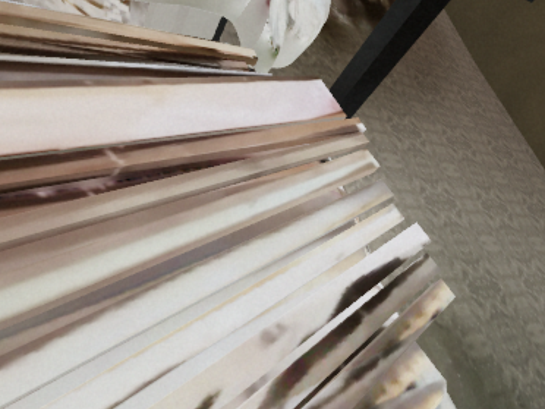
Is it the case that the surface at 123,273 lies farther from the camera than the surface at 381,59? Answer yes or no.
No
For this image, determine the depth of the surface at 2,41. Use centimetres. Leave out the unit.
36.8
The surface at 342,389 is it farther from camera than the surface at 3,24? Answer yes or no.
No
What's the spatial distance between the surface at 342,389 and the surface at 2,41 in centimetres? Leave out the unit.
38.5
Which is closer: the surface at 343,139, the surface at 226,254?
surface at 226,254
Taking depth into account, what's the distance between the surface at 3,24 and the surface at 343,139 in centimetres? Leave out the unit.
31.2
